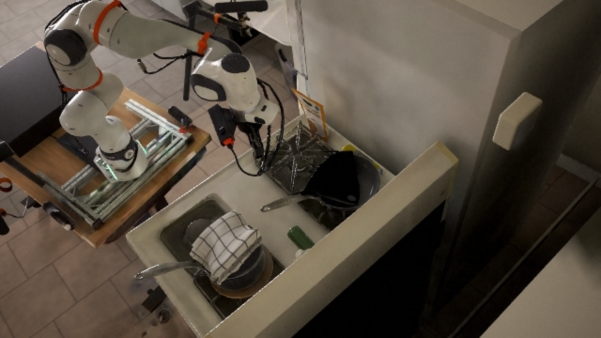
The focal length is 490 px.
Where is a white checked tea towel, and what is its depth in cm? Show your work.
Pixel: (211, 247)
Endpoints: (204, 266), (246, 224)
Span in the image = √((246 − 204)² + (266 − 224)²) = 59 px
Actual span ≈ 15.3 cm
Depth = focal length × actual span / span in the image = 490 × 15.3 / 59 = 127.1 cm
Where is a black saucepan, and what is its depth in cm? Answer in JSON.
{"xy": [227, 284], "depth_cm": 128.2}
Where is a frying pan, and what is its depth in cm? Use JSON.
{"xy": [370, 176], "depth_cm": 152.2}
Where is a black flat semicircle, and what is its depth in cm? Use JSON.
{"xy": [338, 184], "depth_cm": 151.3}
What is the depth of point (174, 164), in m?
1.926
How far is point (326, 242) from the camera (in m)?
1.137
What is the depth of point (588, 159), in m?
2.486
